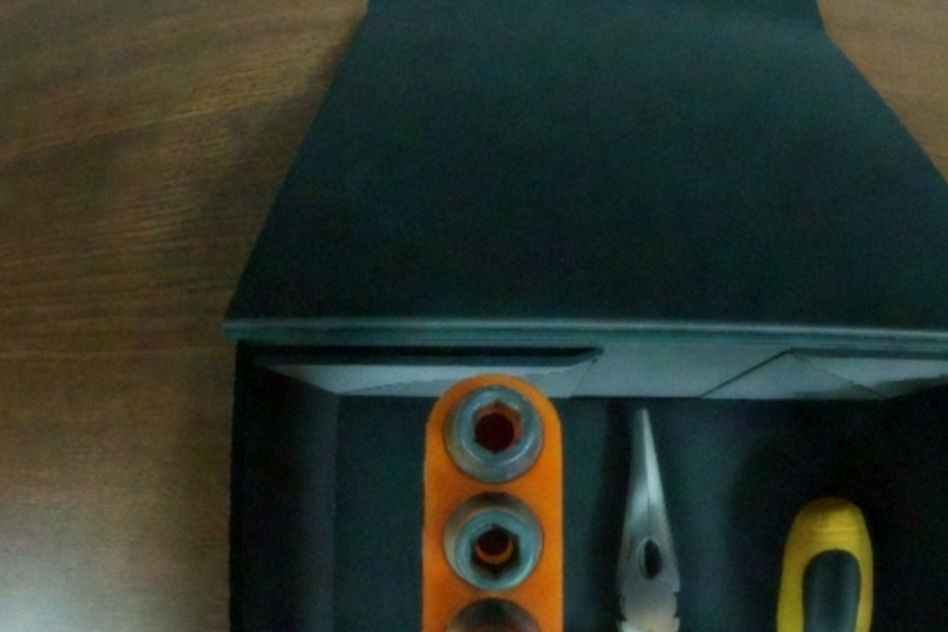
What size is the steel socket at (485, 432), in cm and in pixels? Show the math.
Actual size ≈ 1.1 cm
Opposite edges: (445, 432), (542, 432)
Size in pixels = 542 - 445 = 97 px
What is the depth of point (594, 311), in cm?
12.9
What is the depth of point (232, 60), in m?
0.238
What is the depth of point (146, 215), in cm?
22.5
